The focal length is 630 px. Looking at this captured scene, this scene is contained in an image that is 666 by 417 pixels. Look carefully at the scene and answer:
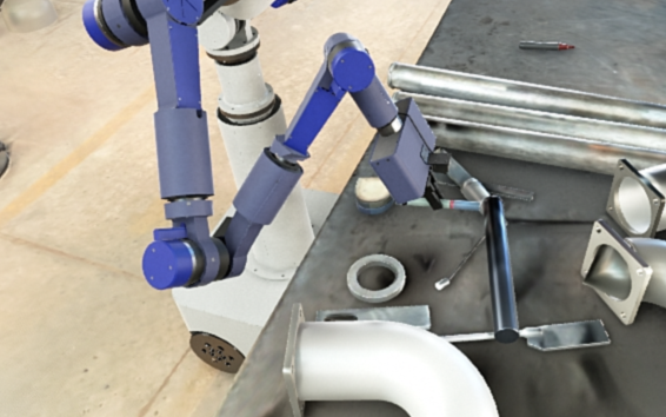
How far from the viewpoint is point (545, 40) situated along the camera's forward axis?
4.701ft

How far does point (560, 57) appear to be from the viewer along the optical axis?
4.502 feet

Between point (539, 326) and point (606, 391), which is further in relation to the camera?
point (539, 326)

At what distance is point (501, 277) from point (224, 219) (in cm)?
133.7

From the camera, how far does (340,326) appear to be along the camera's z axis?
0.780m

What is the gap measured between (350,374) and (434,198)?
34.7cm

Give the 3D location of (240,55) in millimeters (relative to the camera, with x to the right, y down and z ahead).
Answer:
(-200, -333, 1405)

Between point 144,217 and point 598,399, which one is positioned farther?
point 144,217

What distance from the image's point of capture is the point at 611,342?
2.697 ft

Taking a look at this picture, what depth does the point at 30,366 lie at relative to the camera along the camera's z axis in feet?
6.851

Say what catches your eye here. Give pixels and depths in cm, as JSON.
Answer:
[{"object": "steel ring", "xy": [392, 263], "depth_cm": 96.6}, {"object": "steel elbow", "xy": [639, 207], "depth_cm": 97.8}]

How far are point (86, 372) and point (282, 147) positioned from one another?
4.926 feet

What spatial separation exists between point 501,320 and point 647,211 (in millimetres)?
388

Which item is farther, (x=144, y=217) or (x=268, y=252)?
(x=144, y=217)

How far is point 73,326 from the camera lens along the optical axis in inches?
86.27

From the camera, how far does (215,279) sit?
91.4 centimetres

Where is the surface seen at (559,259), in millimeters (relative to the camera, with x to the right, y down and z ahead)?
(345, 78, 941)

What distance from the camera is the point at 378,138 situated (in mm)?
932
